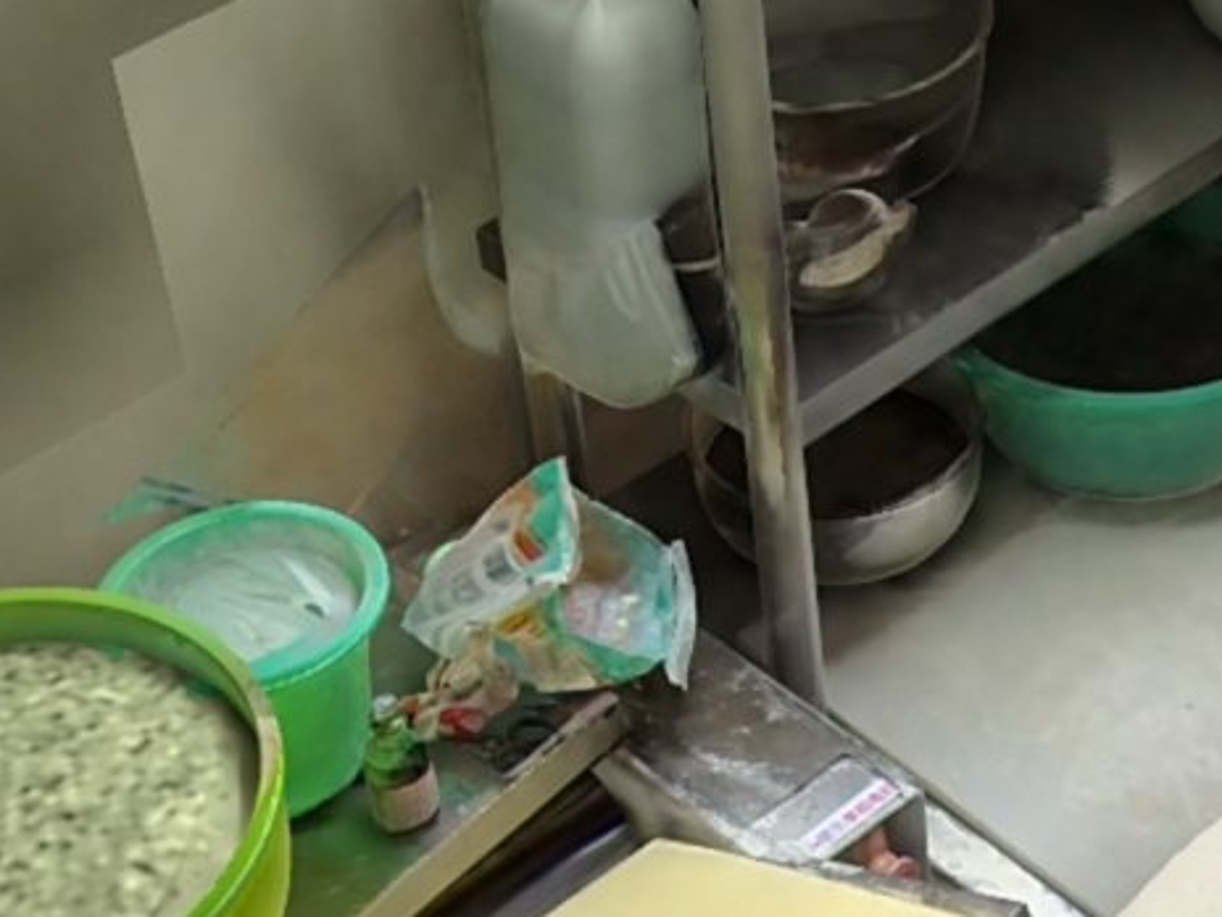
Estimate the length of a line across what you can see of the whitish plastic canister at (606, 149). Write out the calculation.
Actual span ≈ 15.7 cm
Opposite edges: (498, 161), (708, 139)
Span in pixels = √((708 − 498)² + (161 − 139)²) = 211 px
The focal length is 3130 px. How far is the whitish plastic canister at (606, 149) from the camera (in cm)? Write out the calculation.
Depth = focal length × actual span ÷ span in pixels = 3130 × 15.7 ÷ 211 = 232.9 cm
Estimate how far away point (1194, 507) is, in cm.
267.6
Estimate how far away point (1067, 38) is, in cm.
267.6
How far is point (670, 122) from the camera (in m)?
2.181
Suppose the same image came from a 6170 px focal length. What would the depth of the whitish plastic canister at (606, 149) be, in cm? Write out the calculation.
Depth = focal length × actual span ÷ span in pixels = 6170 × 15.7 ÷ 211 = 459.1 cm
